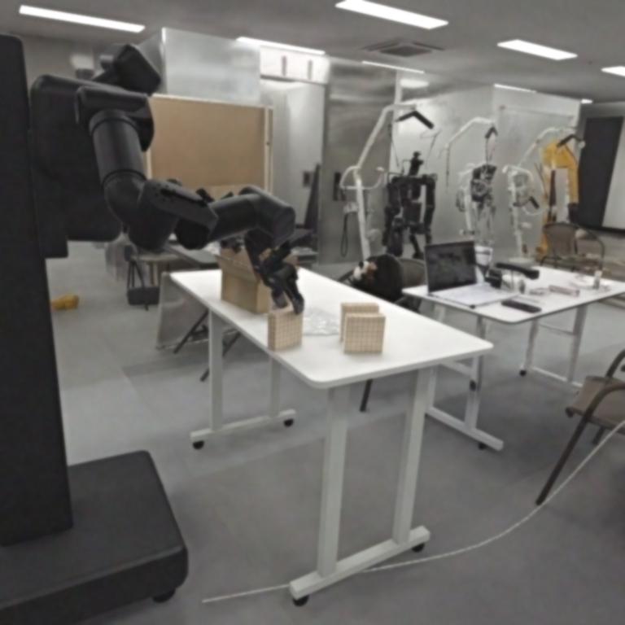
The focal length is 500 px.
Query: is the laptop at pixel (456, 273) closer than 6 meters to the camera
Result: yes
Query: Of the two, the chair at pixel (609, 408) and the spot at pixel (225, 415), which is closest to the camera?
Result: chair at pixel (609, 408)
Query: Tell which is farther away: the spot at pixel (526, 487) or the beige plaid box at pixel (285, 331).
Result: spot at pixel (526, 487)
